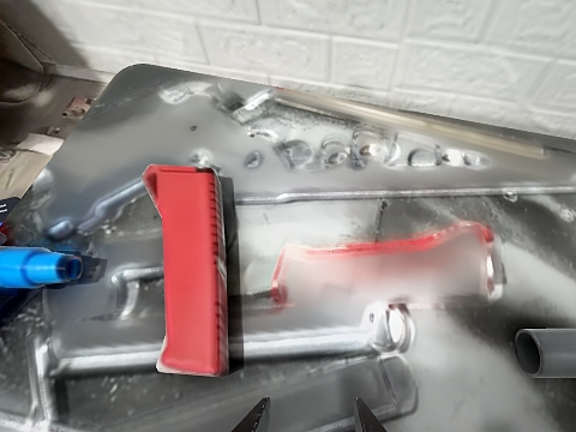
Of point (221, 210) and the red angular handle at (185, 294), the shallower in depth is the red angular handle at (185, 294).
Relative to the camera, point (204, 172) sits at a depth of 20.5 cm.
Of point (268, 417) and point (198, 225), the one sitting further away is point (198, 225).
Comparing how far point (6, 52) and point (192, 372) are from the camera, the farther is point (6, 52).
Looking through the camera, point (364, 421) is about 9.1 cm away.
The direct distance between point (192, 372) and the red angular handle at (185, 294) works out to 3.6 cm.
